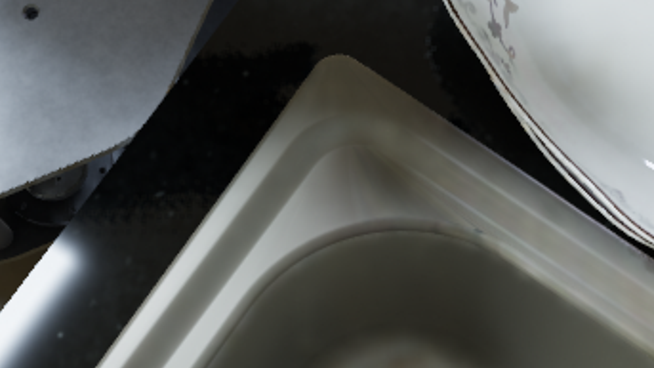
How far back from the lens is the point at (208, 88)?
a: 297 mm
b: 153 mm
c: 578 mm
c: 578 mm
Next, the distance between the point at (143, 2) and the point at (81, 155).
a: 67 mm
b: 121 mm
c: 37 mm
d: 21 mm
b: 121 mm
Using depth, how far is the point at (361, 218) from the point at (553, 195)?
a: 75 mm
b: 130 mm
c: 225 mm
a: 75 mm
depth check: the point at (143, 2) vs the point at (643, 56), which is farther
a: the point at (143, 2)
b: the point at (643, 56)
a: the point at (143, 2)
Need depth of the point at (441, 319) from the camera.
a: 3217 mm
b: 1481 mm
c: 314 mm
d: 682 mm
d: 682 mm
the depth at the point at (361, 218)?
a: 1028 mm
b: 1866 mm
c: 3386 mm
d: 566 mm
d: 566 mm
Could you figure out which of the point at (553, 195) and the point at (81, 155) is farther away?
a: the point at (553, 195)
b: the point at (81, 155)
b: the point at (81, 155)
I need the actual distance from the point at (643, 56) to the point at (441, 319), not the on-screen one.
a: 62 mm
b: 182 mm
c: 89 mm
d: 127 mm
b: 182 mm
